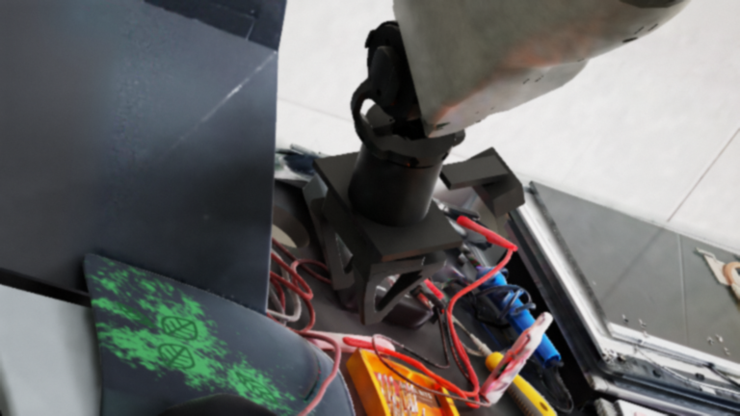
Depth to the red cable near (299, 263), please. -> The depth is 1.99 m.
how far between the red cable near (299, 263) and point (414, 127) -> The distance is about 0.22 m.
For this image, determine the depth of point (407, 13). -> About 1.68 m from the camera.
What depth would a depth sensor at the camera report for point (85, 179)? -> Looks like 1.78 m.
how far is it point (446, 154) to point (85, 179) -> Roughly 0.24 m in a straight line.
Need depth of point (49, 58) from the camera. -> The camera is 1.79 m from point (49, 58).
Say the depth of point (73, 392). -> It's roughly 1.66 m from the lens.
